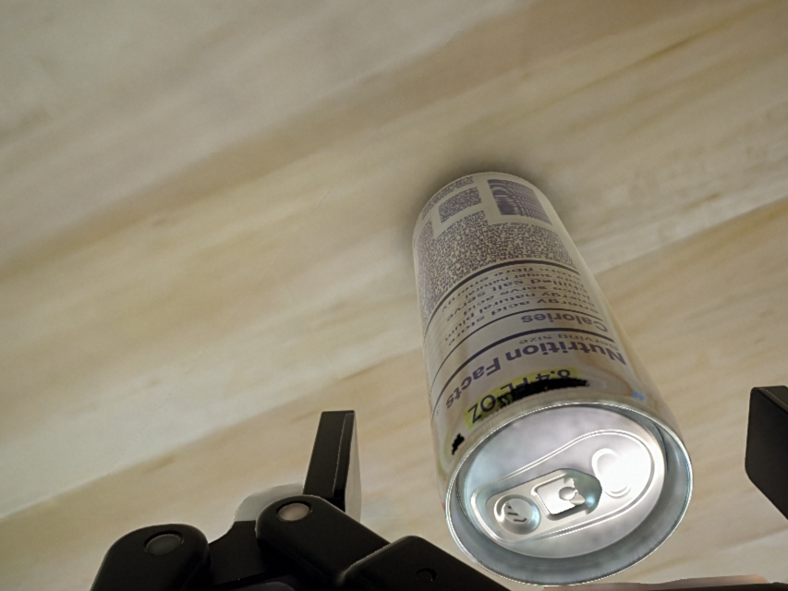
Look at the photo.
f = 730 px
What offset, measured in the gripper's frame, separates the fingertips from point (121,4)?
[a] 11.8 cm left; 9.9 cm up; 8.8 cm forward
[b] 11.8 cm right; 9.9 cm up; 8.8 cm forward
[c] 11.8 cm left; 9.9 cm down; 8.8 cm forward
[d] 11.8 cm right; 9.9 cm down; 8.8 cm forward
a

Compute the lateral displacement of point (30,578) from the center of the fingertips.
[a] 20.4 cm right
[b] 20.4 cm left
b

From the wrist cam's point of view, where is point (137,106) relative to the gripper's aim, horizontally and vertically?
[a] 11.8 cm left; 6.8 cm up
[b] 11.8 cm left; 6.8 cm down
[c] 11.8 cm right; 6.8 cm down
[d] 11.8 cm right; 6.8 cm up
a

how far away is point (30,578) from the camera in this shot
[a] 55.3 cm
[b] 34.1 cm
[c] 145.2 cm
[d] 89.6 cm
b

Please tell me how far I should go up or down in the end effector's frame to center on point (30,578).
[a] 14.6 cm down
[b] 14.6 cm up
a

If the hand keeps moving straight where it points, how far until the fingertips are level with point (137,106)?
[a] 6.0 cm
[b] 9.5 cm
b

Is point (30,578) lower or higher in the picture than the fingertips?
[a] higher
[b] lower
b

